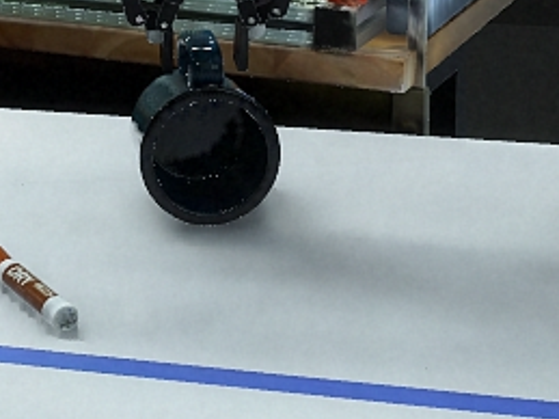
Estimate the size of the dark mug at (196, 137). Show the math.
Actual size ≈ 12.5 cm
Opposite edges: (157, 79), (247, 211)
Size in pixels = √((247 - 157)² + (211 - 79)²) = 160 px
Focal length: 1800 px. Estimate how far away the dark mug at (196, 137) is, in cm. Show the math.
Depth = focal length · actual size / size in pixels = 1800 · 12.5 / 160 = 140.6 cm
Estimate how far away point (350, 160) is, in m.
1.471
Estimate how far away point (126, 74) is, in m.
1.693
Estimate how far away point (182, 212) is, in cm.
131.6
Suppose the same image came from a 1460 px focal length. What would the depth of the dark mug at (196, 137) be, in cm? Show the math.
Depth = focal length · actual size / size in pixels = 1460 · 12.5 / 160 = 114.1 cm
